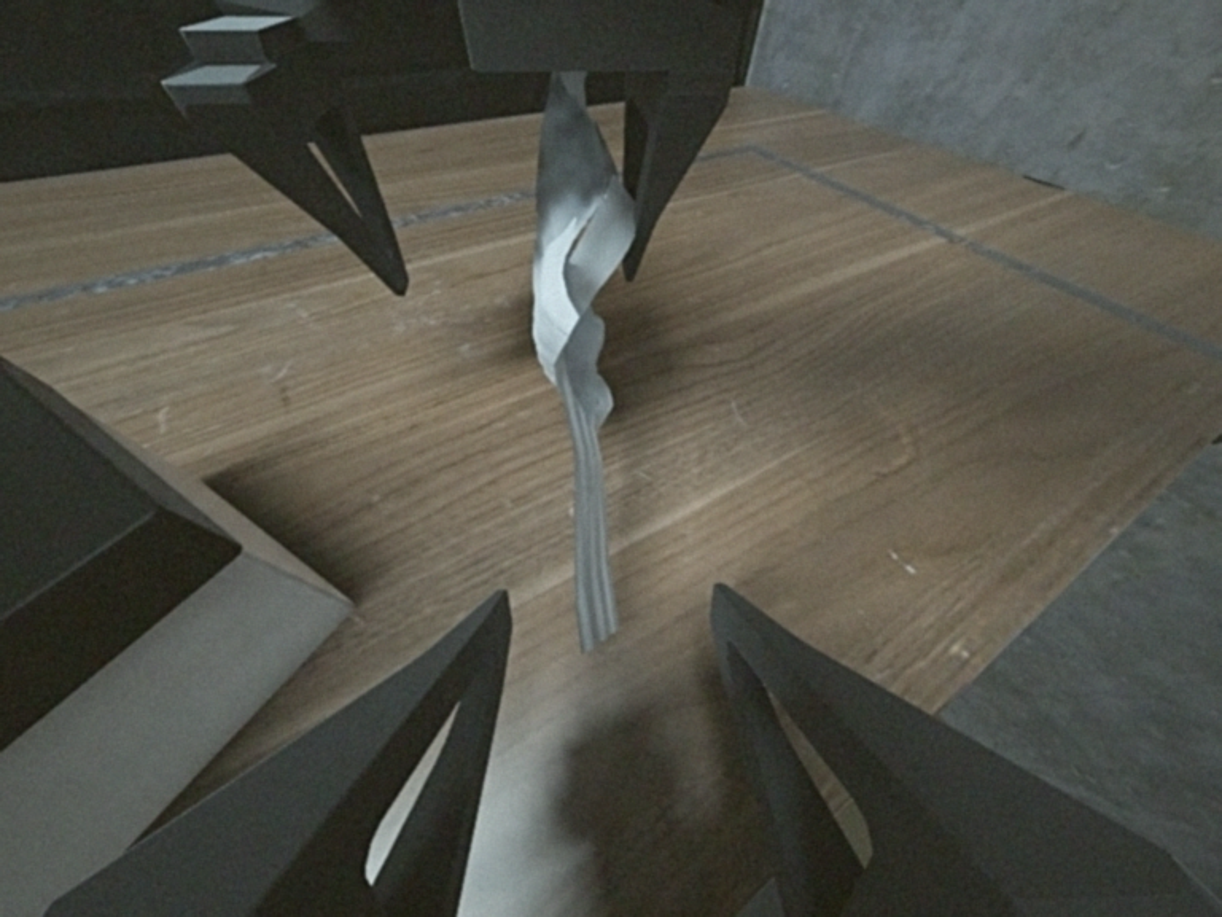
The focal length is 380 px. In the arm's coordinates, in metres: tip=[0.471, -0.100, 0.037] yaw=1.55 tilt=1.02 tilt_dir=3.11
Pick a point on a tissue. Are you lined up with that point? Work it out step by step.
Tissue: pixel (559, 274)
Where the gripper would land if lowered vertically: (609, 624)
Gap right in the picture ≈ -0.014 m
Gap up in the picture ≈ 0.081 m
Picture right, in the arm's axes = (cos(yaw), sin(yaw)) = (cos(1.55), sin(1.55)) = (0.021, 1.000)
Picture up, in the arm's axes = (-sin(yaw), cos(yaw)) = (-1.000, 0.021)
Move = gap right × picture right + gap up × picture up = -0.014 × (0.021, 1.000) + 0.081 × (-1.000, 0.021) = (-0.081, -0.012) m
New position = tip + move = (0.471, -0.100) + (-0.081, -0.012) = (0.390, -0.112) m
Length of the move = √((-0.081)² + (-0.012)²) = 0.082 m
Lined up (within 0.02 m)? 0.082 ≥ 0.02, so no
